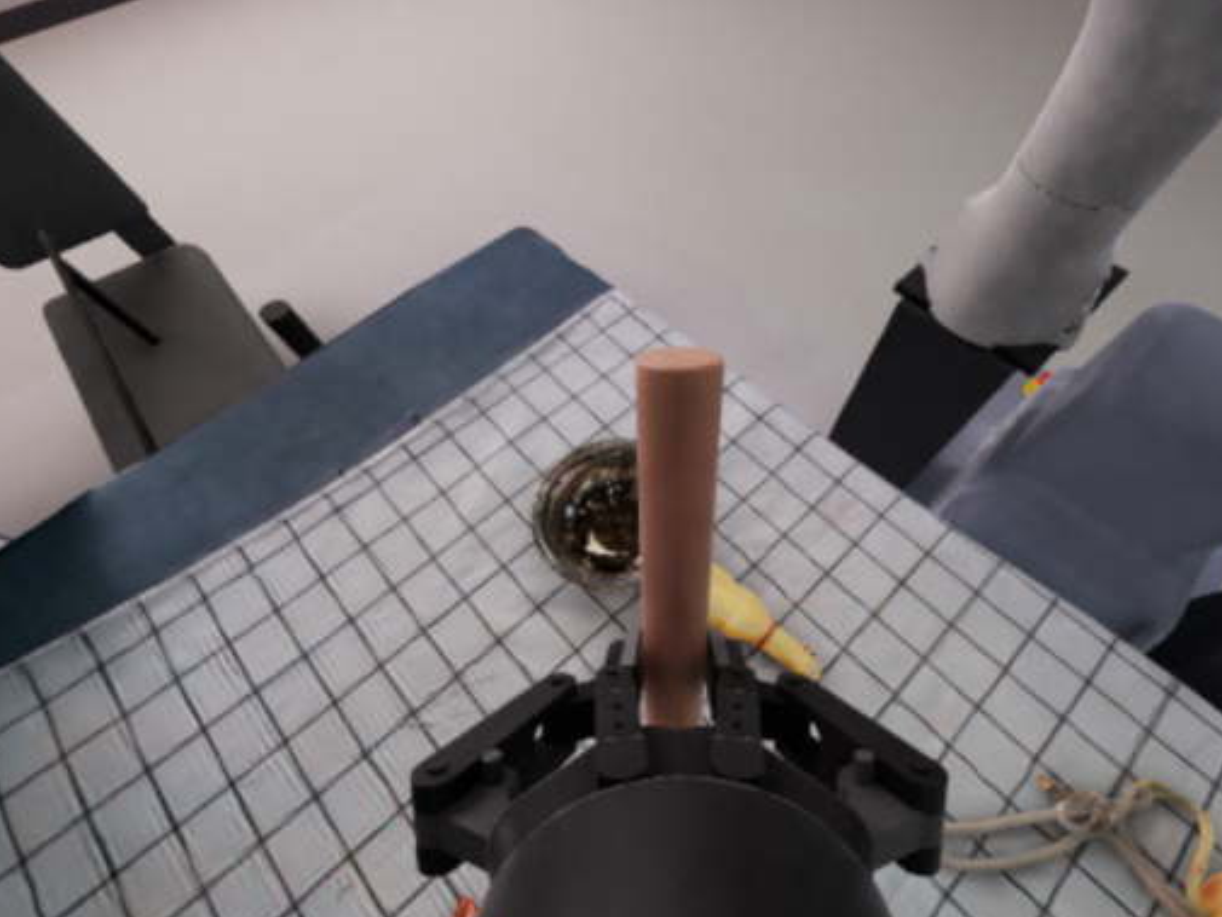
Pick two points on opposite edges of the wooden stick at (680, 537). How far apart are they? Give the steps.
Real size ≈ 2.5 cm
Endpoints: (638, 537), (713, 537)
Size in the image = 713 − 638 = 75 px
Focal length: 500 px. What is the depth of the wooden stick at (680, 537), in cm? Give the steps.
Distance from the camera = focal length × real size ÷ size in the image = 500 × 2.5 ÷ 75 = 16.7 cm
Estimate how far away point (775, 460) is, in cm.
46.3
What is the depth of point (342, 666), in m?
0.385
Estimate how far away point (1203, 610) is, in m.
0.629
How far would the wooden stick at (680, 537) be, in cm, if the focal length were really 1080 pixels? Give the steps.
Distance from the camera = focal length × real size ÷ size in the image = 1080 × 2.5 ÷ 75 = 36.0 cm
